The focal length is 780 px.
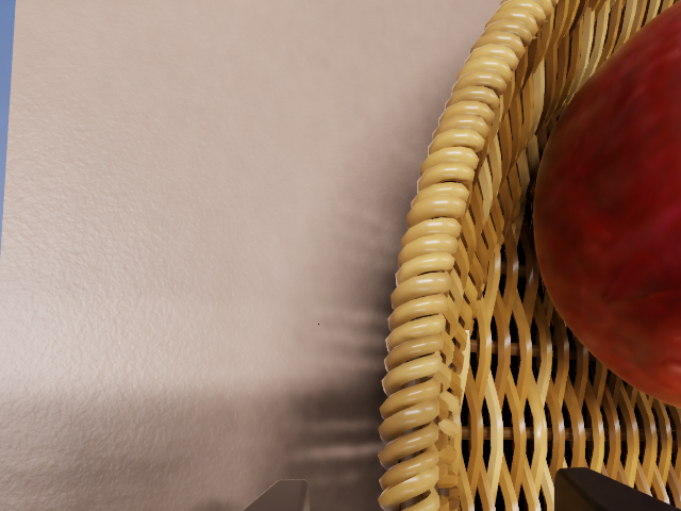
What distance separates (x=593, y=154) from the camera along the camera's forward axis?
12.9cm

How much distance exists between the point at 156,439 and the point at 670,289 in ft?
0.28

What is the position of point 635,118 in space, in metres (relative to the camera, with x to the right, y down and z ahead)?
(0.046, -0.021, 0.120)

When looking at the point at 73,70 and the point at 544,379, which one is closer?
the point at 73,70

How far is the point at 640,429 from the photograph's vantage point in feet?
0.56

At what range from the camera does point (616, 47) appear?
16.6 cm

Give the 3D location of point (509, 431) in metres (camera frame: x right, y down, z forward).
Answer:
(0.033, 0.035, 0.153)

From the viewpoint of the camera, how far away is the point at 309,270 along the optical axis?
14.8 centimetres

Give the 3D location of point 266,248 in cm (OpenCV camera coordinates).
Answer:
(-1.4, -0.1, 14.5)

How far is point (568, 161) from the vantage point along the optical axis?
13.6 cm

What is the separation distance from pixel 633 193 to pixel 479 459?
58 mm

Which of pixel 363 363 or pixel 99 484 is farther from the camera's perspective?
pixel 363 363

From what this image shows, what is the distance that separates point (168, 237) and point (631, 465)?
0.11 m

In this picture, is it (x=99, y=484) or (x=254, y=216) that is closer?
(x=99, y=484)

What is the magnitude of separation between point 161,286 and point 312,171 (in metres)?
0.04

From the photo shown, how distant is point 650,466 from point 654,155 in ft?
0.27

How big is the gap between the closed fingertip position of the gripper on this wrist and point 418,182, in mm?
45

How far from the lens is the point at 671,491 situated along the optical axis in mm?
170

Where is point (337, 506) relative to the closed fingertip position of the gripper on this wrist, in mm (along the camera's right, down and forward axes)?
(-13, 10, 34)

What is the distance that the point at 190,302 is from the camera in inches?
5.33

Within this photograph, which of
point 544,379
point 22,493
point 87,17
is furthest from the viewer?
point 544,379

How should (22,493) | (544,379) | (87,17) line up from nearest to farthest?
1. (22,493)
2. (87,17)
3. (544,379)

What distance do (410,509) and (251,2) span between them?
0.10 metres

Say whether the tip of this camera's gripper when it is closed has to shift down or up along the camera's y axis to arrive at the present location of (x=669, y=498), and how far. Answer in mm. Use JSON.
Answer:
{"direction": "down", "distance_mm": 19}

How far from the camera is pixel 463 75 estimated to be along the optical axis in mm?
115

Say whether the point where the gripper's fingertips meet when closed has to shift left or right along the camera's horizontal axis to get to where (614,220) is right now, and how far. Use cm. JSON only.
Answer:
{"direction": "right", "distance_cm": 3.1}

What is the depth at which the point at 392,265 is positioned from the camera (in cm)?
15.7
